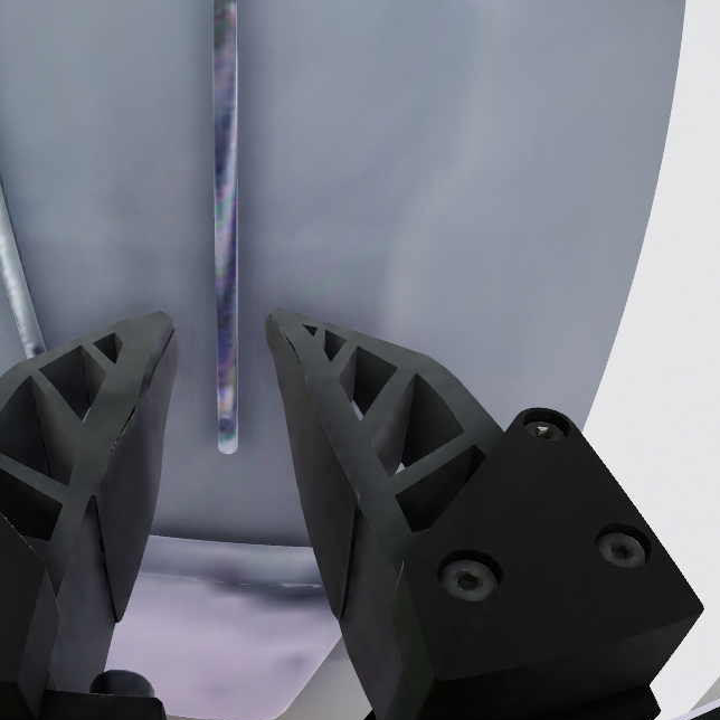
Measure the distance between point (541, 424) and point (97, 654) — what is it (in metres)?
0.06

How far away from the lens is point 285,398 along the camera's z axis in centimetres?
10.6

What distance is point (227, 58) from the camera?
10.6 cm

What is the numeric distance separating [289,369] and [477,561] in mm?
55

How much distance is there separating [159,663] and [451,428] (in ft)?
0.48

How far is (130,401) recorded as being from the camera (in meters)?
0.08

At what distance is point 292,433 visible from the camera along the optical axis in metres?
0.10

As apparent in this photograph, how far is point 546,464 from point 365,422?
25mm

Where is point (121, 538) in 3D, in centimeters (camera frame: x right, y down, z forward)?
(-2.8, 2.3, 7.2)

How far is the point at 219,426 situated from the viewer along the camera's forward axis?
0.15 m

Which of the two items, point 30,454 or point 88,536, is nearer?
point 88,536

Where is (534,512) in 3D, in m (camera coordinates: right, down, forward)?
(0.017, 0.015, 0.058)

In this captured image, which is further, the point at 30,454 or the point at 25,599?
the point at 30,454

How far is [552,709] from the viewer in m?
0.05

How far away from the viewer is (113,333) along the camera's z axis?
0.10m

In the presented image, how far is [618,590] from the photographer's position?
0.05 metres

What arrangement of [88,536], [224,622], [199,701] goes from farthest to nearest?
1. [199,701]
2. [224,622]
3. [88,536]

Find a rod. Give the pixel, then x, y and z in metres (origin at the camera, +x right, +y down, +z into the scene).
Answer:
(229, 357), at (-0.029, 0.000, 0.139)
